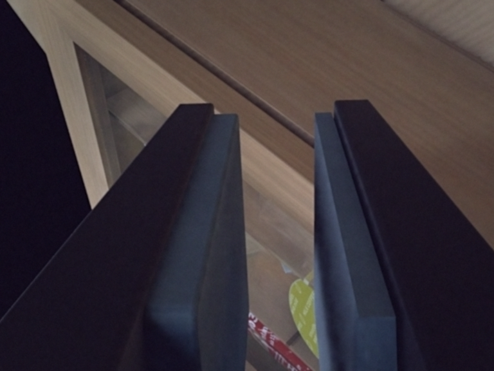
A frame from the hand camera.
Pixel (85,81) sideways from the fingers: how far, in cm? Return JSON. Positive means left.
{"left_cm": 8.4}
Would you need to slide right to line up with pixel (231,15)? Return JSON.
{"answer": false}
How far ahead of your fingertips is pixel (231,15), counting only the way the gripper faces, in cm? Return JSON.
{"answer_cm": 14.8}
After a 41 centimetres push forward along its pointing axis, is the end effector still shy of pixel (85,81)? Return JSON.
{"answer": false}
